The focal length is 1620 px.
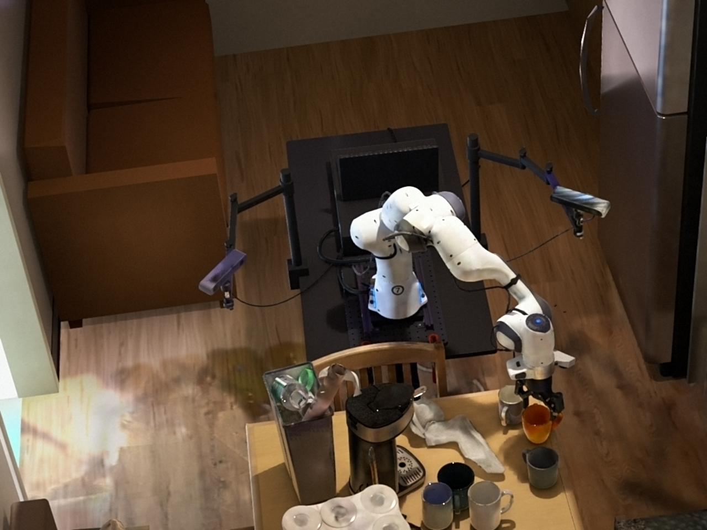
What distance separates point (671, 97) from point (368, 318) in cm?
117.7

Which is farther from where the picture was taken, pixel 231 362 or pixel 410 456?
pixel 231 362

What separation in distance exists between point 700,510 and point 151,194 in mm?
2331

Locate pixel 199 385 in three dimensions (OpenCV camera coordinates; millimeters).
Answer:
(-581, 456, 6119)

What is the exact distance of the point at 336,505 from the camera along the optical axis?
4.239 m

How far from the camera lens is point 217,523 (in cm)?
561.1

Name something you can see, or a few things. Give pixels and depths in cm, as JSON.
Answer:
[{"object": "laptop", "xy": [419, 170], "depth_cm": 540.0}, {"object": "white towel", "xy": [453, 430], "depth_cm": 476.5}, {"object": "cardboard tube", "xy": [320, 402], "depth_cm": 437.6}, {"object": "clear jar", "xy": [285, 388], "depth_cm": 441.7}, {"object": "gray mug", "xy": [544, 471], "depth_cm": 455.6}, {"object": "chair", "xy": [400, 353], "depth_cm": 495.4}]

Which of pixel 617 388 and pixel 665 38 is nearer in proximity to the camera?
pixel 665 38

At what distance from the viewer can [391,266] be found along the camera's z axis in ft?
16.299

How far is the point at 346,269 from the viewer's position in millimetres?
5302

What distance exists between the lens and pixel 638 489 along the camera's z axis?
558.3 centimetres

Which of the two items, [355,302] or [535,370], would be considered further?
[355,302]

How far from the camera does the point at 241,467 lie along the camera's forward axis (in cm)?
579.6

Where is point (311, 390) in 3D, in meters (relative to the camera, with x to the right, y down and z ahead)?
(-0.119, 0.357, 4.622)

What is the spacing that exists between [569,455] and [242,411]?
1.216 m

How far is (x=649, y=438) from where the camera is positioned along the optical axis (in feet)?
18.875

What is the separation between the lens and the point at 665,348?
19.079 feet

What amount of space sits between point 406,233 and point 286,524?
0.886m
